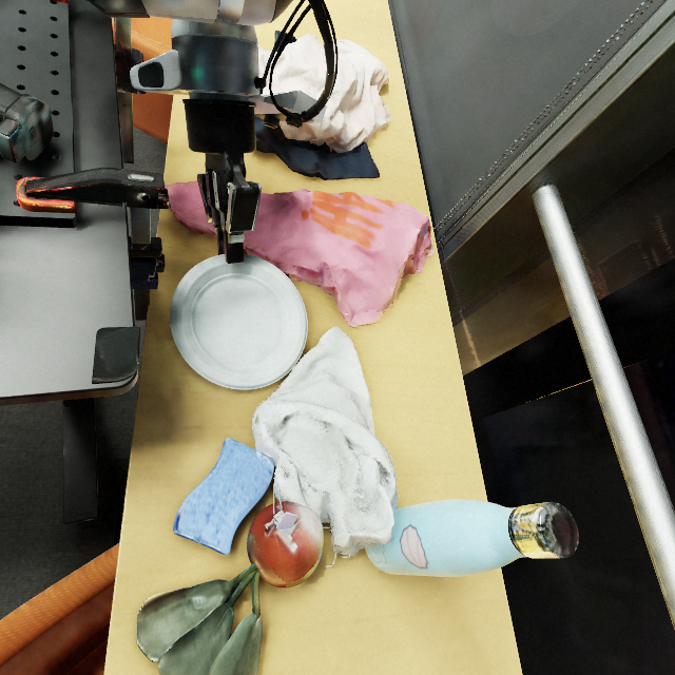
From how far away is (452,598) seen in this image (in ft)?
1.78

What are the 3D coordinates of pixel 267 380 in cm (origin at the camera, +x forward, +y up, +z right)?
(55.3, -5.3, -8.7)

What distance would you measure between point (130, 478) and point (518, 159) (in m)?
0.70

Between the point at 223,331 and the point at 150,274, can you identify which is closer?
the point at 150,274

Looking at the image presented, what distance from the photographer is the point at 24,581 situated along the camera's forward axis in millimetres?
962

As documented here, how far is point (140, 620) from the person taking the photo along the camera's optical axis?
1.346 feet

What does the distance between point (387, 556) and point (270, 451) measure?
16.6cm

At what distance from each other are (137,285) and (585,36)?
66.5cm

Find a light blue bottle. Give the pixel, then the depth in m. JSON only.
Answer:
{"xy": [466, 524], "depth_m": 0.375}

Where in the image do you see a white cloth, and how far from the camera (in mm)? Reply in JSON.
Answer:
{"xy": [311, 470], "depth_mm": 494}

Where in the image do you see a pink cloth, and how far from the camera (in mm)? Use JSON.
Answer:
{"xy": [397, 237], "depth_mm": 679}

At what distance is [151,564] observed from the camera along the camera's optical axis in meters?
0.44

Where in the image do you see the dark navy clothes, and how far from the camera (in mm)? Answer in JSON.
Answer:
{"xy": [336, 165], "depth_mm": 770}

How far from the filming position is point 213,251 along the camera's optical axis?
2.013 feet

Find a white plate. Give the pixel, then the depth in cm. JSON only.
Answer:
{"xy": [222, 303], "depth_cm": 56.3}

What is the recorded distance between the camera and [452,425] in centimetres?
64.8

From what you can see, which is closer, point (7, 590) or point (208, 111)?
point (208, 111)

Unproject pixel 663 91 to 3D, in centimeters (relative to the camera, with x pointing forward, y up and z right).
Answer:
(55.5, 30.5, 40.5)

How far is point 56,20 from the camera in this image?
1.456 feet

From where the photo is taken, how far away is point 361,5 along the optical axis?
3.430ft

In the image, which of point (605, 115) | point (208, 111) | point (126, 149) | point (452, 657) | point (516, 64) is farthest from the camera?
point (516, 64)

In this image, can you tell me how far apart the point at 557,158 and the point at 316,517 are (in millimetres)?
586
